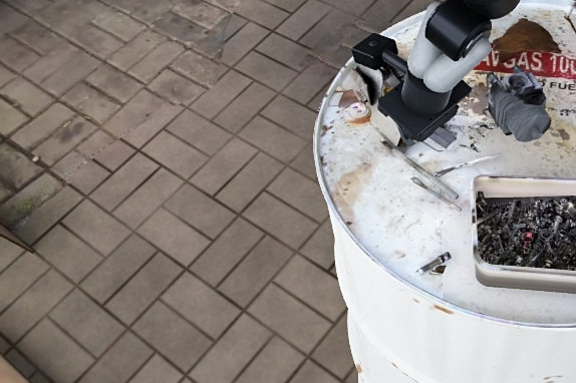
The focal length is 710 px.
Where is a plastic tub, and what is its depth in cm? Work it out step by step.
Pixel: (506, 183)
Endpoints: (535, 290), (539, 176)
Size in the image = sqrt((539 - 535)^2 + (290 - 176)^2) = 114 px
Real size ≈ 14.3 cm
Depth = focal length * real size / size in the image = 710 * 14.3 / 114 = 89.1 cm
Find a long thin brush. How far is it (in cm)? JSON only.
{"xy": [451, 194], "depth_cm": 94.3}
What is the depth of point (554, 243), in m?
0.86
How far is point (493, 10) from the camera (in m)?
0.73
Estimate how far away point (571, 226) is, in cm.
86.7
